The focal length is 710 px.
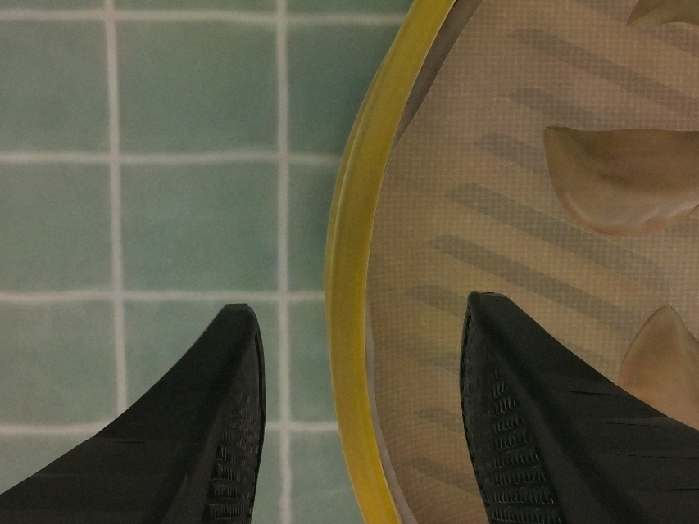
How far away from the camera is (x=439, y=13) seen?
0.421 feet

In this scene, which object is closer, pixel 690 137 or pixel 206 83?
pixel 690 137

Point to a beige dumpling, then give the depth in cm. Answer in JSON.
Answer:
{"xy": [676, 169], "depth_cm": 16.5}

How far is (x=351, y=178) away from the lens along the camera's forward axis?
0.136 metres

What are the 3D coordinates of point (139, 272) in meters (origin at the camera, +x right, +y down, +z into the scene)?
(-0.060, 0.003, 0.202)

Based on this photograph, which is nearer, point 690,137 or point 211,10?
point 690,137

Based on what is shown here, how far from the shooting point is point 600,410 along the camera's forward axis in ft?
0.257

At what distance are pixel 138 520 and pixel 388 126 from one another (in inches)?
3.46

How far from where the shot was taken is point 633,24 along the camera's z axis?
171mm

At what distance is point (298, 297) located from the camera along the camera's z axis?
0.206m

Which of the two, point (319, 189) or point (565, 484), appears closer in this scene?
point (565, 484)

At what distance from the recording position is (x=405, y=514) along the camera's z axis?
162 millimetres

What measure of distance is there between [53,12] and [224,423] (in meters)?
0.151

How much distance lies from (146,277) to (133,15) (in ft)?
0.239

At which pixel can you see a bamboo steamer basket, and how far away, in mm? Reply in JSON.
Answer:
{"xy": [370, 135], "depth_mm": 133}

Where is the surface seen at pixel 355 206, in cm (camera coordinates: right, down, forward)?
(0.1, -1.0, 13.4)

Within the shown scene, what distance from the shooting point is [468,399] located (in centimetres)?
11.6

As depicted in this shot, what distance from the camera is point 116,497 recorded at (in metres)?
0.064

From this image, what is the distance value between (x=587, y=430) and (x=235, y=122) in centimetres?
14.9
